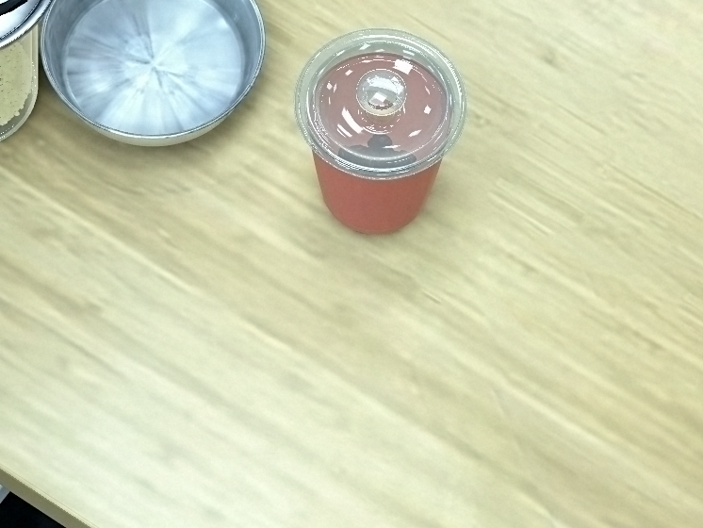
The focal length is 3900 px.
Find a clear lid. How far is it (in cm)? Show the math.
Pixel: (384, 110)
Opposite edges: (294, 103), (467, 103)
Size in pixels = 467 - 294 = 173 px
Physical size ≈ 8.9 cm
Depth = focal length · physical size / size in pixels = 3900 · 8.9 / 173 = 200.6 cm
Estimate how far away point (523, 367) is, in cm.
204.7
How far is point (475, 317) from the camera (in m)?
2.059
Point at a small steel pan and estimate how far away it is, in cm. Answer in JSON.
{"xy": [182, 28], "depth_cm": 212.9}
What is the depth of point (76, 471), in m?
2.005
